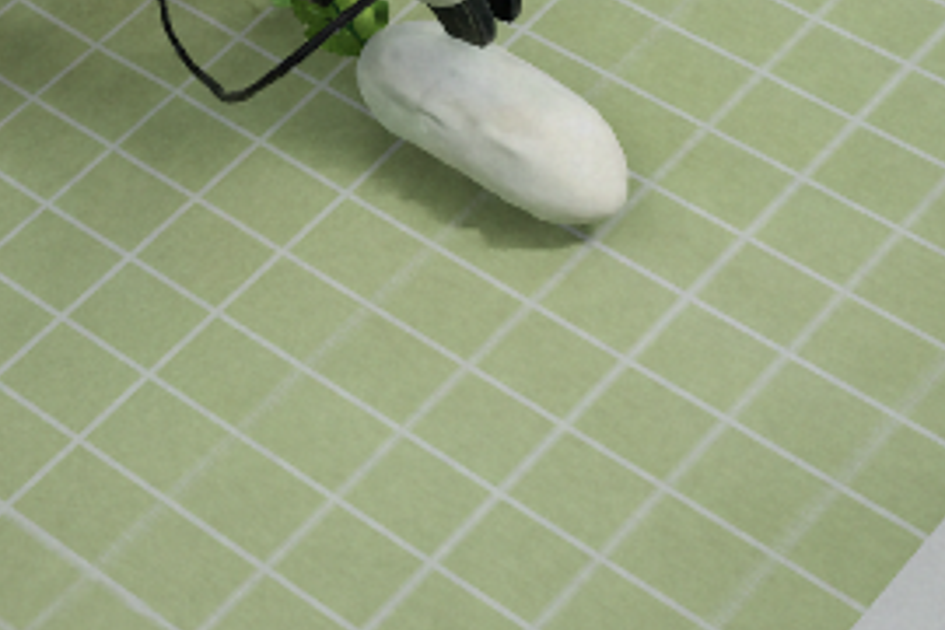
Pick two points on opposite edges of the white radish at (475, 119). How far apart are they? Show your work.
Physical size ≈ 5.0 cm
Endpoints: (449, 164), (513, 56)
Apparent size = √((513 − 449)² + (164 − 56)²) = 126 px
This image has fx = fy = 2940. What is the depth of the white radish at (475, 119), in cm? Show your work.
Distance from the camera = focal length × physical size ÷ apparent size = 2940 × 5.0 ÷ 126 = 116.7 cm
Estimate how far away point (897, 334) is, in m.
1.12
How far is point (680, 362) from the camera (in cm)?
112.5
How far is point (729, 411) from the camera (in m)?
1.11
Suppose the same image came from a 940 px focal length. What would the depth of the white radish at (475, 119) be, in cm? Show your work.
Distance from the camera = focal length × physical size ÷ apparent size = 940 × 5.0 ÷ 126 = 37.3 cm
